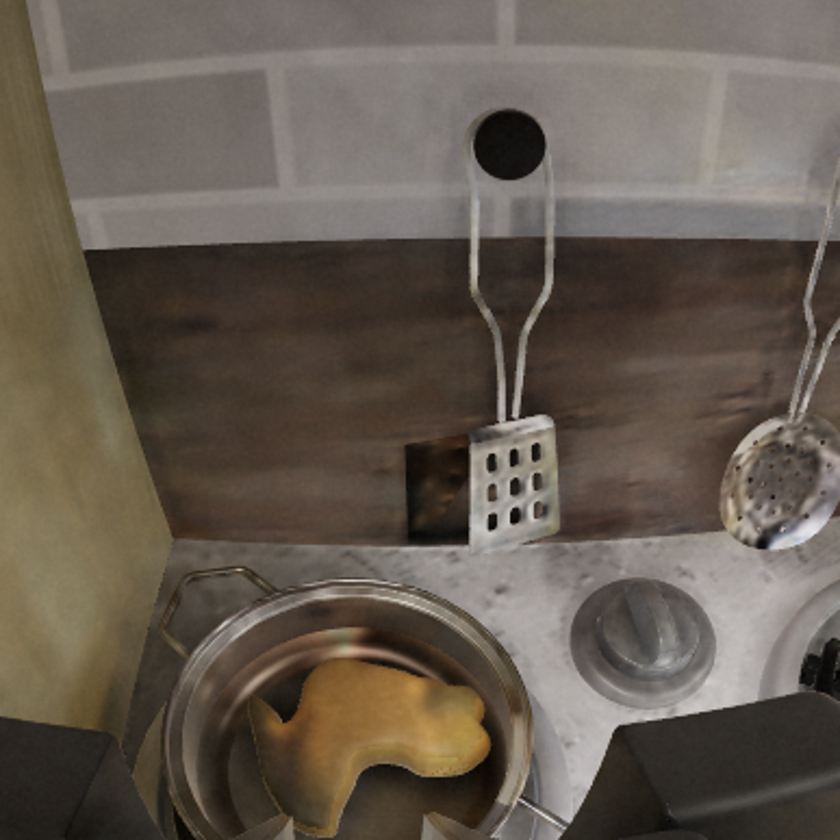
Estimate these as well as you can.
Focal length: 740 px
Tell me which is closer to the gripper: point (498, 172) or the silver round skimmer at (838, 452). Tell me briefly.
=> closer: point (498, 172)
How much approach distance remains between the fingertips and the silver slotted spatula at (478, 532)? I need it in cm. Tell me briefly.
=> 11 cm forward.
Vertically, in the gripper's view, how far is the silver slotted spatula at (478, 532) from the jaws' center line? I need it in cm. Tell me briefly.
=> 2 cm up in the tool frame.
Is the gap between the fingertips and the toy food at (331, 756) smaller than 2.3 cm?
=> No
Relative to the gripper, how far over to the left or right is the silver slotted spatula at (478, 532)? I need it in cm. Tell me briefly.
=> Best guess: 4 cm to the right.
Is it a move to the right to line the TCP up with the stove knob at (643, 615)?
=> Yes
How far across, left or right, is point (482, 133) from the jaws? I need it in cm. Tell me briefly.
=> Approximately 3 cm to the right.
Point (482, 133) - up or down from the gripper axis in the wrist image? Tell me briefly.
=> It's up.
